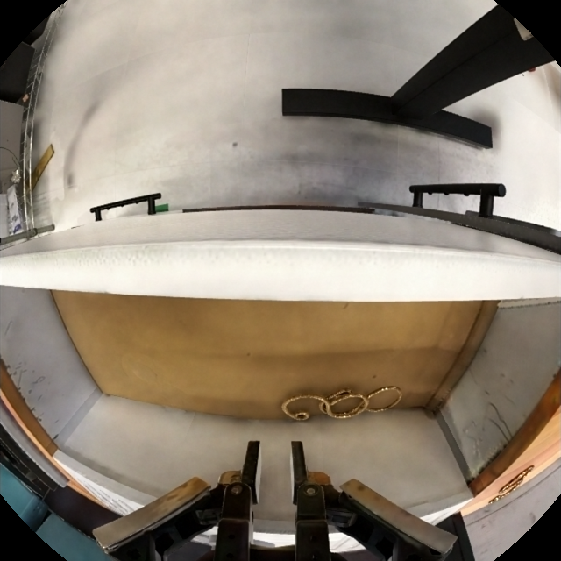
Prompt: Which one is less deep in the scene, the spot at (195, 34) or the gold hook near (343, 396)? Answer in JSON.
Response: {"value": "gold hook near (343, 396)"}

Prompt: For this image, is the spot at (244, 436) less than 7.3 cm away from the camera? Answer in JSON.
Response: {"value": false}

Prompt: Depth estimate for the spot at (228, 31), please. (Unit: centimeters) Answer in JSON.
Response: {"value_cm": 41}

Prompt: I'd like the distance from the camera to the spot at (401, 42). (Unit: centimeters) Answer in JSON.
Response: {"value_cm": 39}

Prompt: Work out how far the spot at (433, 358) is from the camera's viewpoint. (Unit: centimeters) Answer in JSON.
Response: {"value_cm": 14}

